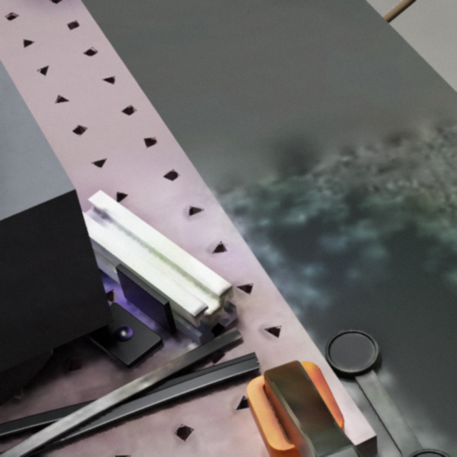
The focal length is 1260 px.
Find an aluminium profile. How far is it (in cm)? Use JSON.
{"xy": [152, 278], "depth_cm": 49.3}
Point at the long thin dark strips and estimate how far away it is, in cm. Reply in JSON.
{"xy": [52, 433], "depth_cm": 46.7}
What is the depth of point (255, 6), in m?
0.654
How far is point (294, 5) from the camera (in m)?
0.651
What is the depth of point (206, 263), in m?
0.523
